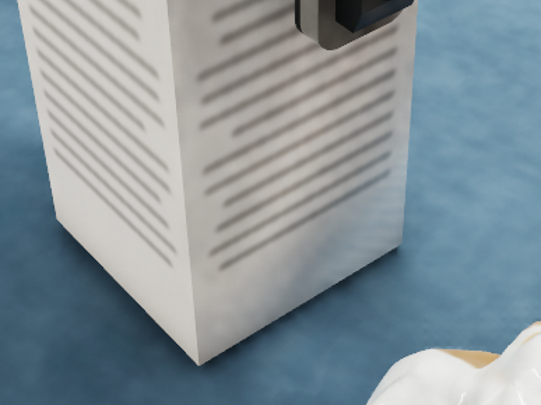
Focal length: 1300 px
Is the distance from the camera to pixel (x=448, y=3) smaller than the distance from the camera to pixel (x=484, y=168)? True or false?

False

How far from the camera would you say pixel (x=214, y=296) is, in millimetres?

284

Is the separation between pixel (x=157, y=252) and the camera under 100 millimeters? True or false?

False

